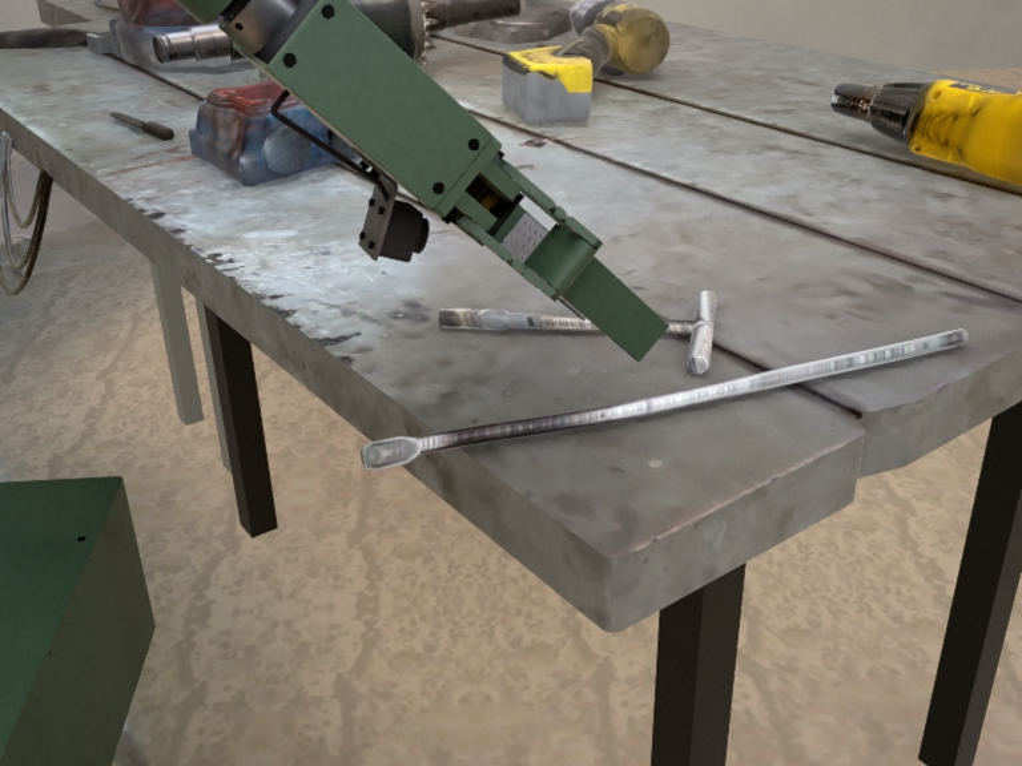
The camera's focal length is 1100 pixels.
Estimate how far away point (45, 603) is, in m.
1.28
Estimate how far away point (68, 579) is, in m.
1.32
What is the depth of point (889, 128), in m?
0.96
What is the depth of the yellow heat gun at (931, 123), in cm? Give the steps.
Real span ~ 6.3 cm
Edges: (922, 153), (945, 80)
Span in the image = sqrt((945 - 922)**2 + (153 - 80)**2) = 77 px
Depth = focal length * real span / span in the image = 1100 * 6.3 / 77 = 90.0 cm
